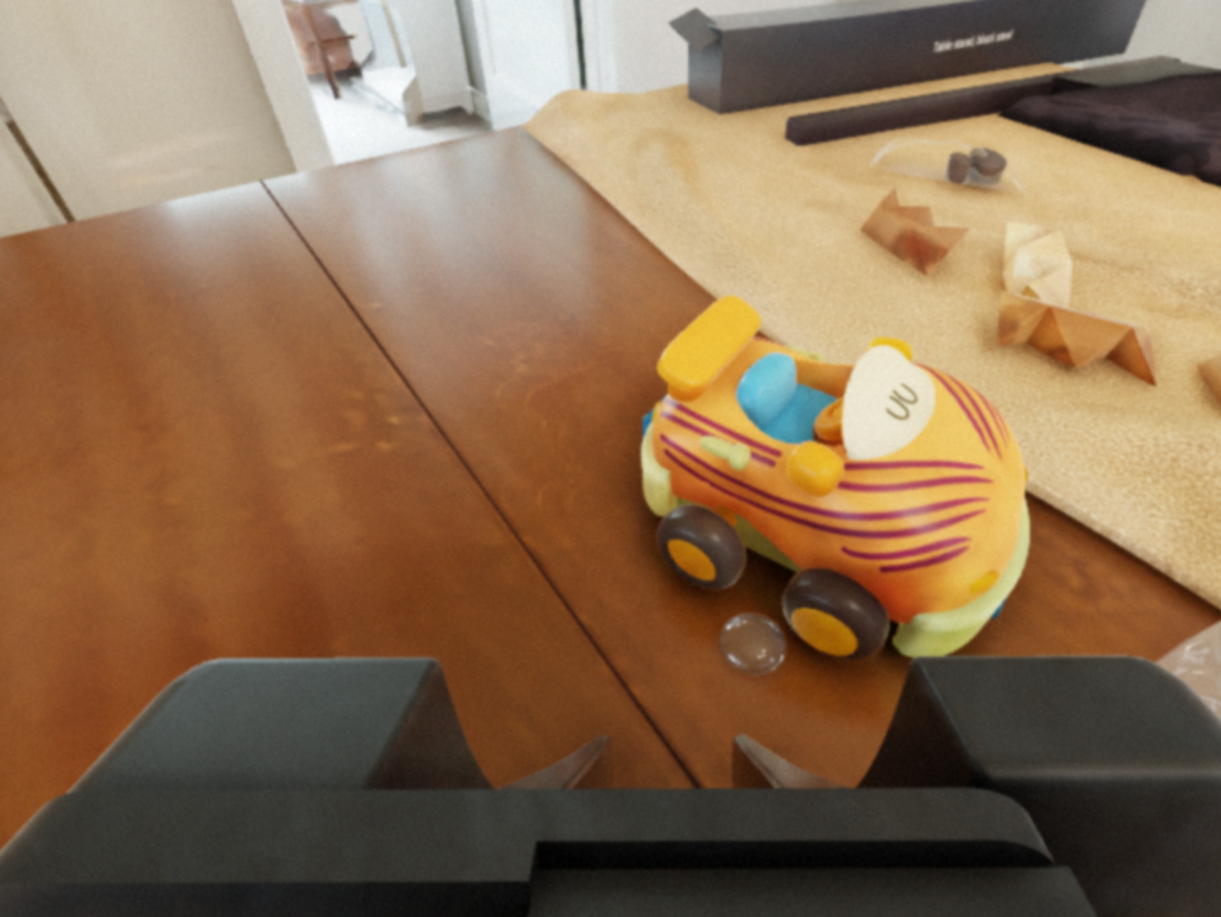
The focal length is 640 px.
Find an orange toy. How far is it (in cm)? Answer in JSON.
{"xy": [907, 479], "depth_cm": 16.4}
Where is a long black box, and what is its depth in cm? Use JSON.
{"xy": [870, 48], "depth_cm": 58.8}
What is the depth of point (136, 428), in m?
0.265
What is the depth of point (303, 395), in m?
0.282
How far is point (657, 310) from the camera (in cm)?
33.5
